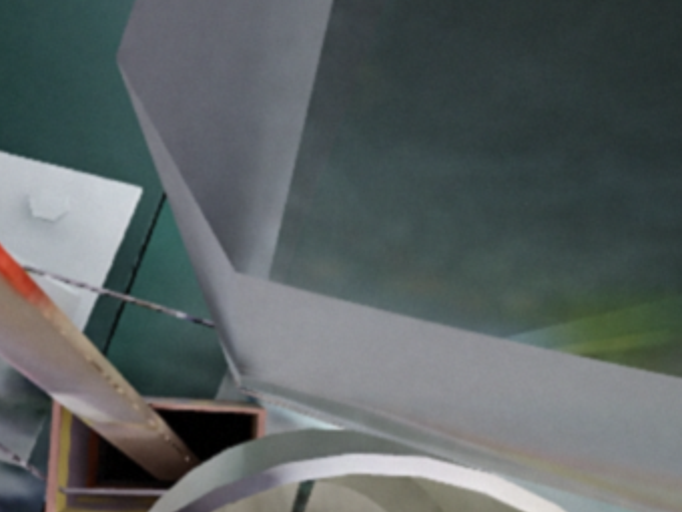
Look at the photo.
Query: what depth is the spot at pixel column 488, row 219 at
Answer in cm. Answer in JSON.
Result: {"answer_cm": 12.5}
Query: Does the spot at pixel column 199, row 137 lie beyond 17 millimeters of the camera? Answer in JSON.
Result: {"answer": true}
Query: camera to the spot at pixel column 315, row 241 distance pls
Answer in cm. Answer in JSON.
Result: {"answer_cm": 17.8}
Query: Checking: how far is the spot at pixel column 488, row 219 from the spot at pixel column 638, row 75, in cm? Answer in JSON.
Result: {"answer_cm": 5.3}
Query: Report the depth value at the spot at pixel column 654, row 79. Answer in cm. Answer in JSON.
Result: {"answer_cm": 7.3}
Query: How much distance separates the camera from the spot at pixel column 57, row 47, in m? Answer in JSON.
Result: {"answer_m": 0.440}
